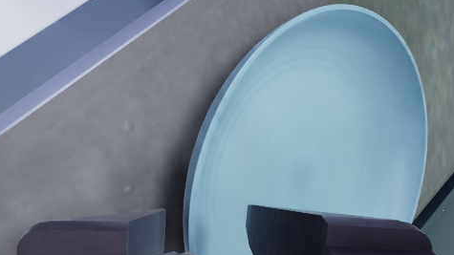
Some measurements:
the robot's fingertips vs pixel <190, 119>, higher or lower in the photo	Lower.
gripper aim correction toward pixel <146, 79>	Left 2.9 cm, up 6.0 cm.
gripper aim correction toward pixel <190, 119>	Left 0.9 cm, up 3.9 cm.
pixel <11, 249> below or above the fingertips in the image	Below.
